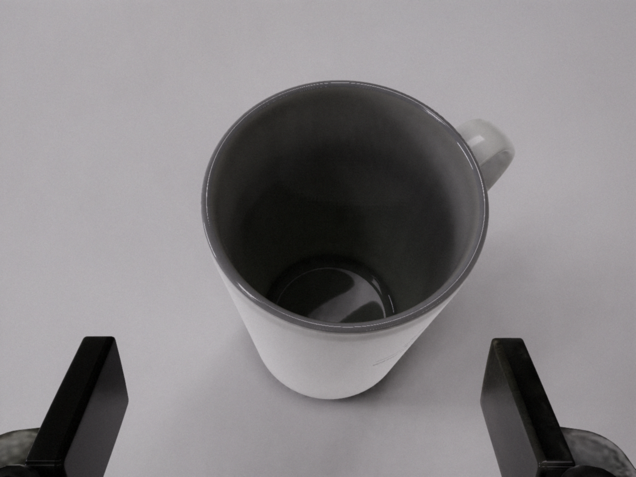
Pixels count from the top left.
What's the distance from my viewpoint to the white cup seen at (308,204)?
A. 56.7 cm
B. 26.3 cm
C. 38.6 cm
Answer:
B
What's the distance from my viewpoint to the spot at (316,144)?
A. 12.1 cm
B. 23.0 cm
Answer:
B
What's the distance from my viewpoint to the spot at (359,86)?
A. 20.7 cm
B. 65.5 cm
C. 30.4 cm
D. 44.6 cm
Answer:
A
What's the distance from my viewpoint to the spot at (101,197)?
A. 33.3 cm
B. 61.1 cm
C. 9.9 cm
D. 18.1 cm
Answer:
A
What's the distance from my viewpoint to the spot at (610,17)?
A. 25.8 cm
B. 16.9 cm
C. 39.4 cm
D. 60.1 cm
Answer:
C
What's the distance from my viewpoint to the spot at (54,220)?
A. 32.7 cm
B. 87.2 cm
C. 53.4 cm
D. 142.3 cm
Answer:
A
